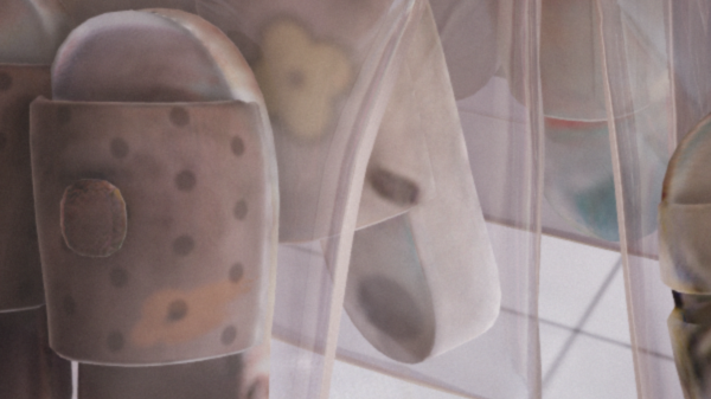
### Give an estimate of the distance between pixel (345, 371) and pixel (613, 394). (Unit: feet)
0.5 feet

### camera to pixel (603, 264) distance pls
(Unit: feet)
5.4 feet

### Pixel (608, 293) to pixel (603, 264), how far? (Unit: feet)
0.1 feet

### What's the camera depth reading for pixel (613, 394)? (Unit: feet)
5.1 feet

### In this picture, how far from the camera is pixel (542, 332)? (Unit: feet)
5.2 feet

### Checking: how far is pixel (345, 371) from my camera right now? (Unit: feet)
5.1 feet

